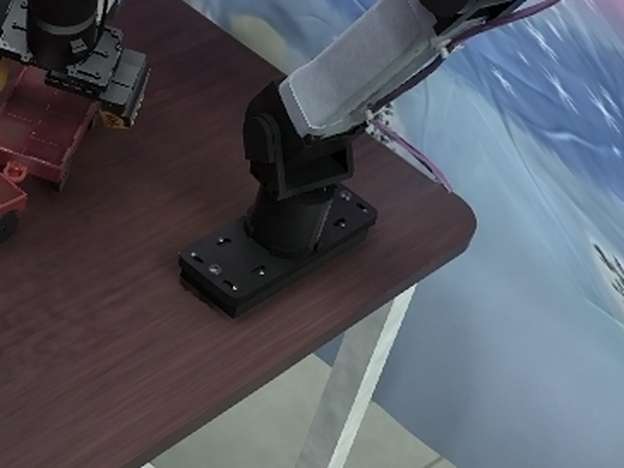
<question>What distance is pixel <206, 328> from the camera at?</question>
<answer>130 centimetres.</answer>
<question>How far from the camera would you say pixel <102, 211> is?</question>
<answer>138 centimetres.</answer>
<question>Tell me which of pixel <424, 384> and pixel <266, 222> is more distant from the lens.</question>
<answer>Pixel <424, 384>.</answer>
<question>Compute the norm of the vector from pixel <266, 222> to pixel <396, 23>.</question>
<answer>25 centimetres.</answer>
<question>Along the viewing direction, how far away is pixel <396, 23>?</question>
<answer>116 centimetres.</answer>
